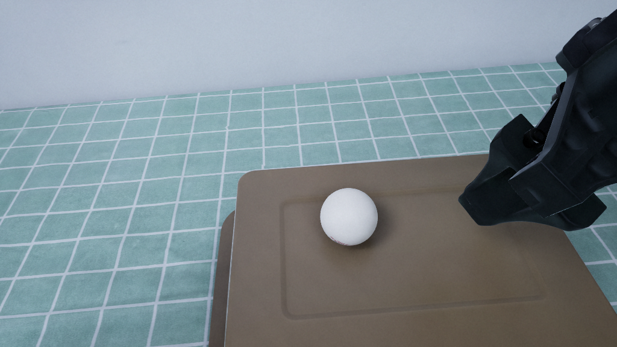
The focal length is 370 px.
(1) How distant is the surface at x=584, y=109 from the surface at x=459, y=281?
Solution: 13.6 cm.
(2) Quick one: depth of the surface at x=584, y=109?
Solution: 15.7 cm.
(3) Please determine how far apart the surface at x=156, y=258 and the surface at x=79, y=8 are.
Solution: 33.1 cm.
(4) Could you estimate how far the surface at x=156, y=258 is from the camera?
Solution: 37.1 cm.
